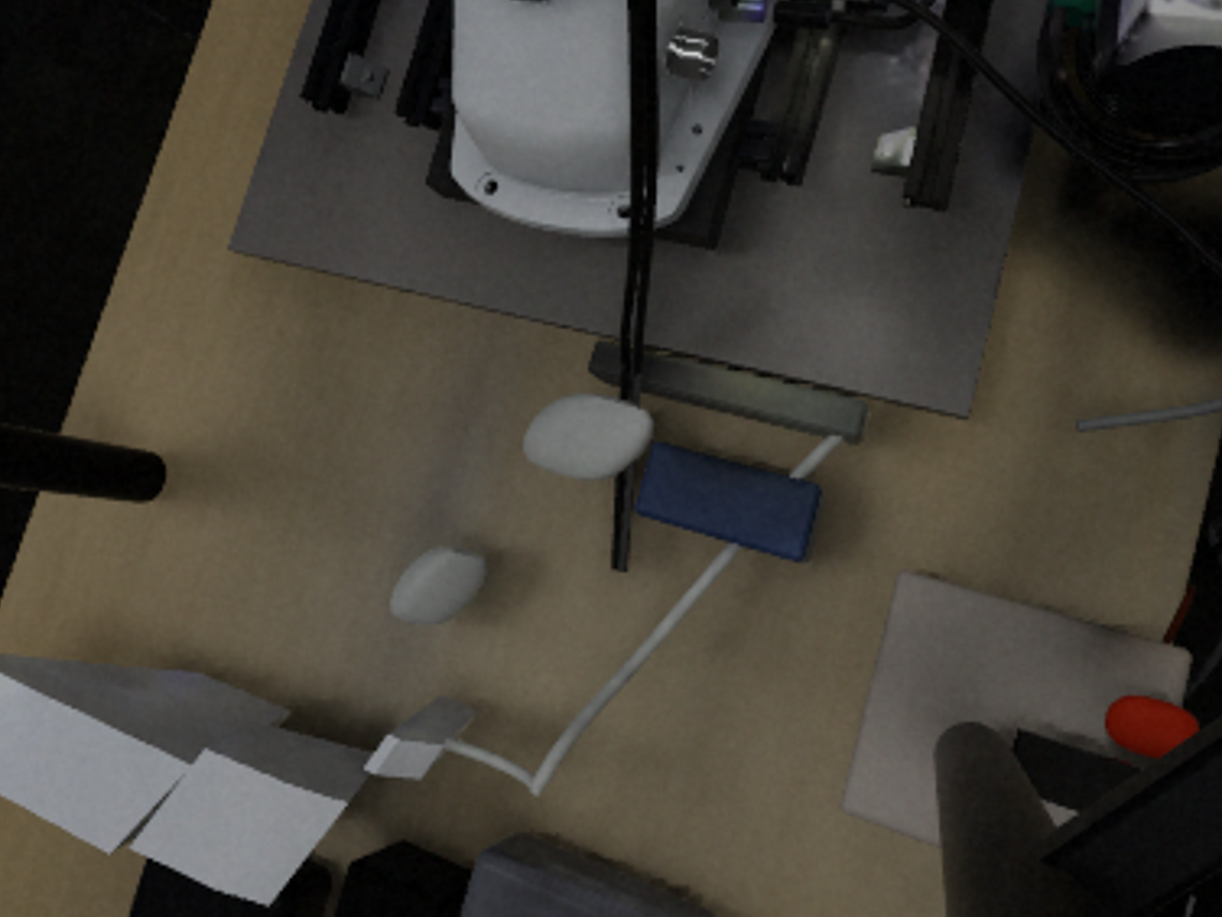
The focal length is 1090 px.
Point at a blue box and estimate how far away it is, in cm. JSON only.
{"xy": [758, 499], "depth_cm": 54.0}
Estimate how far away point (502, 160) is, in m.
0.581
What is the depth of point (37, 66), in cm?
199.1
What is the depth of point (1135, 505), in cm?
52.3
